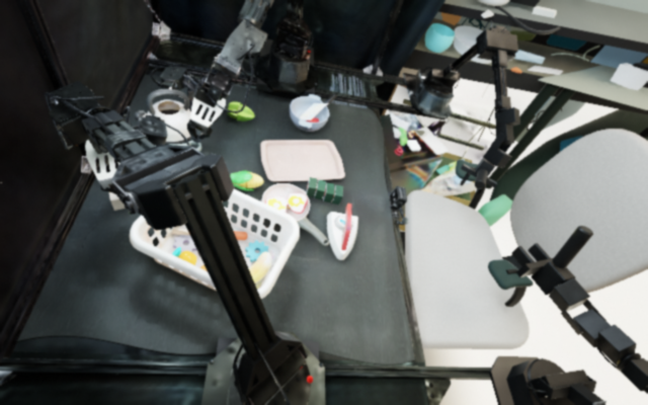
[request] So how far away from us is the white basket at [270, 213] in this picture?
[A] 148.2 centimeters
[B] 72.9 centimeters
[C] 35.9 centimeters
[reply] B
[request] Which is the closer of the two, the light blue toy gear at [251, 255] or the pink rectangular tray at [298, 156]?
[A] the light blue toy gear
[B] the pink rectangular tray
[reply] A
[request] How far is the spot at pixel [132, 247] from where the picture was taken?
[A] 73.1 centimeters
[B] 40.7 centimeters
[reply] A
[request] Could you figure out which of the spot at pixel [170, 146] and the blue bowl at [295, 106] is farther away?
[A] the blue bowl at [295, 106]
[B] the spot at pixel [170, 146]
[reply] A
